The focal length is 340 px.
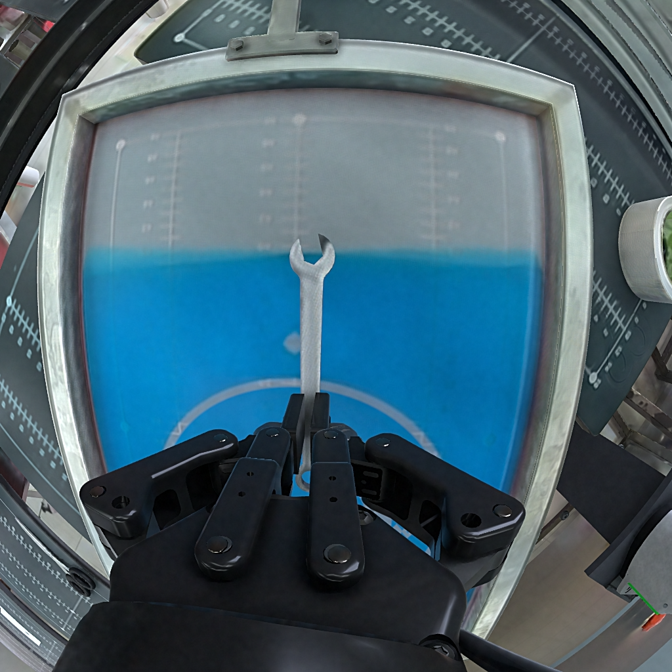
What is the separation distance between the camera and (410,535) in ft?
0.891

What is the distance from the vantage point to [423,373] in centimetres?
24.7

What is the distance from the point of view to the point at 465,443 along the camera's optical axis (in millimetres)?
256

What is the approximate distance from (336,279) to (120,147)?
0.225 m

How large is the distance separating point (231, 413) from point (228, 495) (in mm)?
186

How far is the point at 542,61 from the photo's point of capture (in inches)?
8.10

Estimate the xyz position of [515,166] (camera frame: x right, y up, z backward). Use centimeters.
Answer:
(14.3, 13.5, -22.2)

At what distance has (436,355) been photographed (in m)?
0.245

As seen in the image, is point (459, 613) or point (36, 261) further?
point (36, 261)

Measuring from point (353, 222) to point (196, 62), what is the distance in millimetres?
182

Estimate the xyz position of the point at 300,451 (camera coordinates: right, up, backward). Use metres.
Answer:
(-0.015, -0.049, -0.139)

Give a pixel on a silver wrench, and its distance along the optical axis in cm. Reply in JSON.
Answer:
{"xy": [310, 363], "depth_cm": 15.8}

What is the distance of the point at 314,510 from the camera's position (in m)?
0.074

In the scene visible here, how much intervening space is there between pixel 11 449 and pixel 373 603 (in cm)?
47.8

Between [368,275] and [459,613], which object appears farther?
[368,275]

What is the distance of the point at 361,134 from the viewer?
221mm

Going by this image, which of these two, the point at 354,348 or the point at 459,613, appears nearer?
the point at 459,613

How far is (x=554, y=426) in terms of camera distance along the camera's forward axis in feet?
0.745
